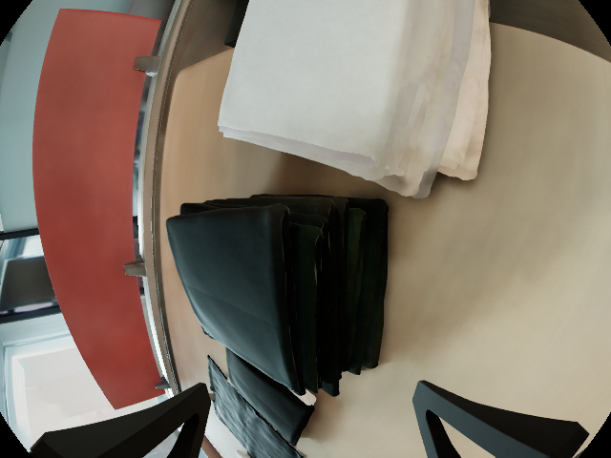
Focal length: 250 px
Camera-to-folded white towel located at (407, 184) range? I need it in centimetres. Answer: About 14.5 centimetres.
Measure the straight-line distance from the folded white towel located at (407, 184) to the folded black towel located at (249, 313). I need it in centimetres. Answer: ~14.0 centimetres
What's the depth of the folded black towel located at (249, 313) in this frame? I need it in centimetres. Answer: Estimated at 16.9 centimetres.
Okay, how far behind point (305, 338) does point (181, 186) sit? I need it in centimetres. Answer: by 30.9 centimetres
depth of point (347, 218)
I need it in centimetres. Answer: Roughly 17.4 centimetres from the viewpoint.
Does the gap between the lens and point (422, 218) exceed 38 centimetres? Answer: no
